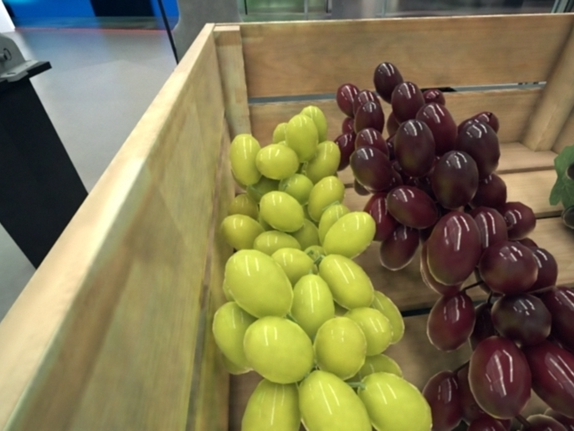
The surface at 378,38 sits 0.29 m from the camera.
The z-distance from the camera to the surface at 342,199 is 0.17 m.
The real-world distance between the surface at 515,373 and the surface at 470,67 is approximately 0.31 m.
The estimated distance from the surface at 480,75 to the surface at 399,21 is 0.11 m.
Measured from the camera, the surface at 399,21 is 0.28 m away.
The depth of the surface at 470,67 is 0.31 m.
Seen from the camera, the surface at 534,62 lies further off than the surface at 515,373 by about 0.22 m.
